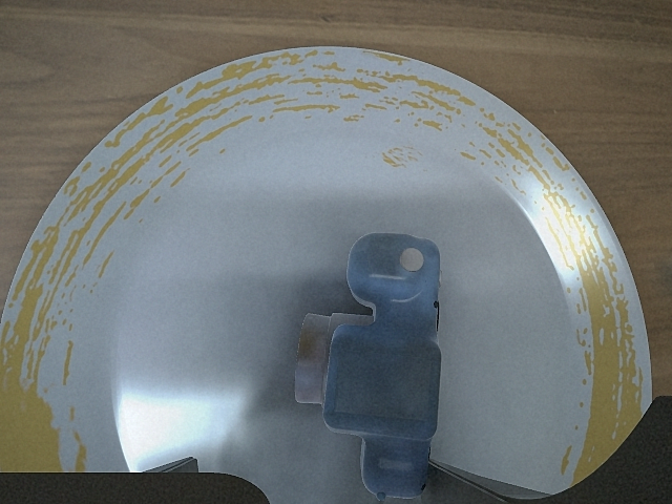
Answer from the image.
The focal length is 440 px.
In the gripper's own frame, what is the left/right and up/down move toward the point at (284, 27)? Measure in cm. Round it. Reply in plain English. The horizontal and vertical correction to target the point at (284, 27) is 1 cm left and 14 cm up.
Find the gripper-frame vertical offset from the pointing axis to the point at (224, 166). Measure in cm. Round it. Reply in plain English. From the hand camera's perspective, the point at (224, 166) is offset from the gripper centerline by 9 cm up.
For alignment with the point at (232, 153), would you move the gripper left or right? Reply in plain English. In the photo, the point at (232, 153) is found to the left of the gripper.
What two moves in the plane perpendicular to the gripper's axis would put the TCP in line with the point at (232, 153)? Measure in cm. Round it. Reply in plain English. In gripper coordinates, pointing the fingers straight at the point at (232, 153) calls for a shift of 3 cm left and 9 cm up.
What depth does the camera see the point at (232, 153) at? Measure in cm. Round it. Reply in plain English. In camera coordinates, the point at (232, 153) has a depth of 19 cm.
